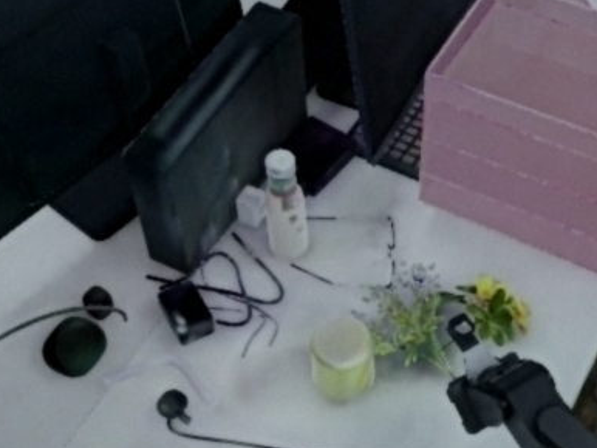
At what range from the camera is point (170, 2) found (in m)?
1.771

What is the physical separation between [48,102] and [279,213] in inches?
13.73

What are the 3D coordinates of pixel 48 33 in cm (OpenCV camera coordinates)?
(-32.9, -25.2, 163.7)

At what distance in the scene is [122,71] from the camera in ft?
5.636

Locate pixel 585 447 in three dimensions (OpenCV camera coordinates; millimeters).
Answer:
(321, 251, 1322)

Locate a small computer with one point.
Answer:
(262,95)

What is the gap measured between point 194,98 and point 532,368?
622 mm

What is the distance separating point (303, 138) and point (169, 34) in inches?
10.58

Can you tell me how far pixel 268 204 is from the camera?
172.0 cm

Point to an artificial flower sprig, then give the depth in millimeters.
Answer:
[419, 309], 1669 millimeters

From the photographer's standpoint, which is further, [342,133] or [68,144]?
[342,133]

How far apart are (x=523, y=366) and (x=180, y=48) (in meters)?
0.755

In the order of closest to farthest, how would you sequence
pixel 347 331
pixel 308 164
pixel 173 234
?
pixel 347 331
pixel 173 234
pixel 308 164

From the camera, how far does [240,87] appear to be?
1705mm

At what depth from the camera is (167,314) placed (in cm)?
171.7

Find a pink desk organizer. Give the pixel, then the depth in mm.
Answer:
(539, 115), 1580 mm

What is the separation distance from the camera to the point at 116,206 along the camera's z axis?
1.875 m

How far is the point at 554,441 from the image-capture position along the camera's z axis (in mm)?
1323

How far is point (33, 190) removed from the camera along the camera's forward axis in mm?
1738

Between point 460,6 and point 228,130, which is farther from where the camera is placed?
point 460,6
